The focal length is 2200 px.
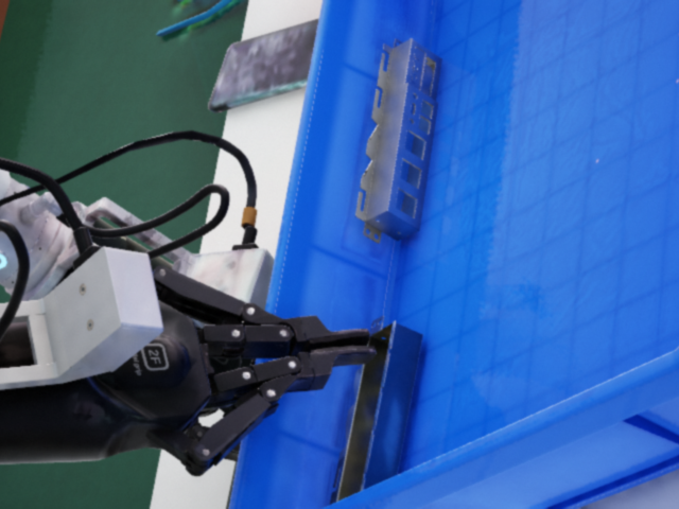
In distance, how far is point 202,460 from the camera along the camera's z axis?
1125 millimetres

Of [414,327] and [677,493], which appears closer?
[677,493]

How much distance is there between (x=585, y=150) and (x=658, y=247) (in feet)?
0.351

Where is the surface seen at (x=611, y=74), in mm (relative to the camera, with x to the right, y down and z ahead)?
(145, -96, 1169)

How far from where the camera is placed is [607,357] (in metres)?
1.064

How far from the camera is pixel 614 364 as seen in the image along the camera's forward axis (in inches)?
41.63

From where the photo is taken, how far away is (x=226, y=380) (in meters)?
1.150

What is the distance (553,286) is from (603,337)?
0.063 m

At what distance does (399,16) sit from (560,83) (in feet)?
0.563

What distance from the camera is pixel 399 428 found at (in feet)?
3.868

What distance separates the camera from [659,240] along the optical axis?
3.512 ft

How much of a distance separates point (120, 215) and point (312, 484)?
0.858 feet

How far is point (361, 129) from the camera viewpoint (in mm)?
1296

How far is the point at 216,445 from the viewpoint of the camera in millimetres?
1130

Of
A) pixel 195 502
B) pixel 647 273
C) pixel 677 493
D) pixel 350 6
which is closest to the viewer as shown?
pixel 677 493

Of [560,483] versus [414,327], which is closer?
[560,483]

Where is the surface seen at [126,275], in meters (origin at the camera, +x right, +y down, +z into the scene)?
(-0.102, 0.010, 1.060)
